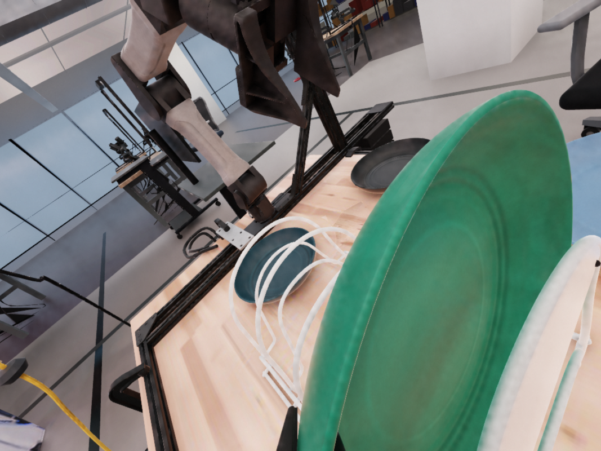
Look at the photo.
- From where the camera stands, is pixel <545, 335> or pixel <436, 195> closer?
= pixel <545, 335>
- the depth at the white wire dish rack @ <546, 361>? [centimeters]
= 9.7
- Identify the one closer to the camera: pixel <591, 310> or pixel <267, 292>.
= pixel <591, 310>
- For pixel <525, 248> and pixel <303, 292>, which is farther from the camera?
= pixel <303, 292>
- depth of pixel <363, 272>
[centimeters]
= 6.1
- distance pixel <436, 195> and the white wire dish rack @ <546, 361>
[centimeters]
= 8.0
